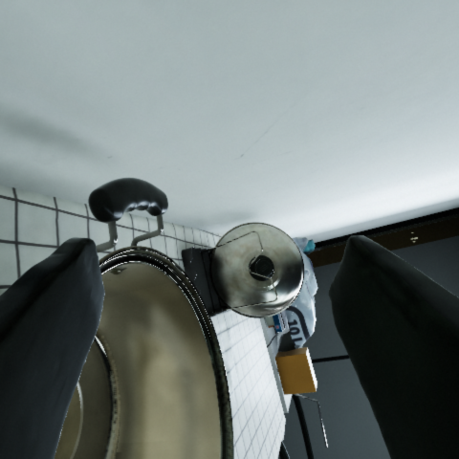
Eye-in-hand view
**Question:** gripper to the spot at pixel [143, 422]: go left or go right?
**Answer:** left

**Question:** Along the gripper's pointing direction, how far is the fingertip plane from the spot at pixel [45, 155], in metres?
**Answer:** 0.171

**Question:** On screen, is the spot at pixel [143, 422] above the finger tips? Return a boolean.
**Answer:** false

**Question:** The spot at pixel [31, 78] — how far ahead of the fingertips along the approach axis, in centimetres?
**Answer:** 11.6

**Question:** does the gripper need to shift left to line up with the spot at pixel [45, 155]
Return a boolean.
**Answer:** true

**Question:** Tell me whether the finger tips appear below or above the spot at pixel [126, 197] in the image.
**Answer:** below

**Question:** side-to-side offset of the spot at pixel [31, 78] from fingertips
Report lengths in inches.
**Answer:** left by 3.7

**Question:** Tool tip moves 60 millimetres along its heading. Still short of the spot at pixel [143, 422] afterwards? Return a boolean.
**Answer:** true

